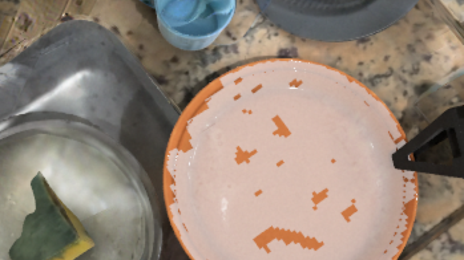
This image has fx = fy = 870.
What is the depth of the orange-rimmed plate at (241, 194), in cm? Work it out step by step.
True size ≈ 23.2 cm
Opposite edges: (169, 218), (392, 156)
Apparent size = √((392 - 169)² + (218 - 156)²) = 231 px
Depth = focal length · true size / apparent size = 870 · 23.2 / 231 = 87.4 cm
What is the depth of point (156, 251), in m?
0.891
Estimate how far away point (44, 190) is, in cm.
96.4
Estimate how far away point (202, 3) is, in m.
0.902
